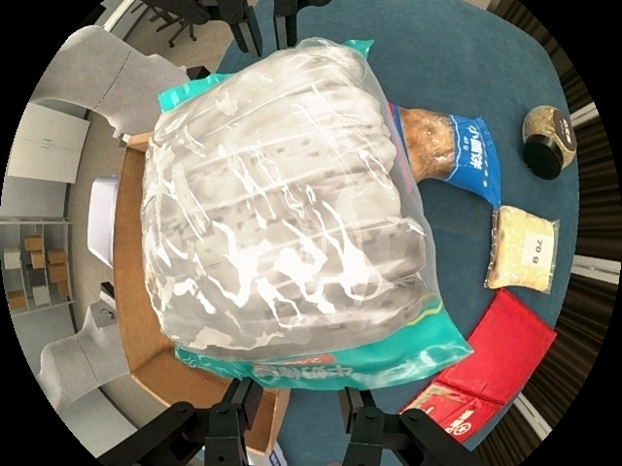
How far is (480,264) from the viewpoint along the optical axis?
0.700 feet

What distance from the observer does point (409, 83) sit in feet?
0.74

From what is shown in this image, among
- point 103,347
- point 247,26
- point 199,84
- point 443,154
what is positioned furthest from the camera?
point 103,347

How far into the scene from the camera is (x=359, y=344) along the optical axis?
0.06 m

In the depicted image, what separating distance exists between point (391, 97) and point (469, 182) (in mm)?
149

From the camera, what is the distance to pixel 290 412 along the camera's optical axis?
0.27 m

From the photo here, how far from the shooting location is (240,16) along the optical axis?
0.07 metres

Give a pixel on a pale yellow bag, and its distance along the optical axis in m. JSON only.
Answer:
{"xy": [532, 240], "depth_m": 0.169}

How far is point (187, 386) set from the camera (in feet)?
0.77

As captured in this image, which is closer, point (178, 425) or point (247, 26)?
point (178, 425)

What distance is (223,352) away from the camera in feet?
0.22

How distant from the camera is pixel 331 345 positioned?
6.2cm

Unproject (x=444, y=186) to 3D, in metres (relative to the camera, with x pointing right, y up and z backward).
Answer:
(0.162, 0.056, -0.222)

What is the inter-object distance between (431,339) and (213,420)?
0.10 metres

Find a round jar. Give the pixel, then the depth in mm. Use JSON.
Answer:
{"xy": [530, 127], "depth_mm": 156}

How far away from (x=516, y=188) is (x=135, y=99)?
1.808 feet

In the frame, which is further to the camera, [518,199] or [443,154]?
[518,199]

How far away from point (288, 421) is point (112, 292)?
18.54 inches

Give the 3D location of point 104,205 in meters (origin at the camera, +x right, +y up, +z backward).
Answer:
(-0.456, 0.061, -0.316)
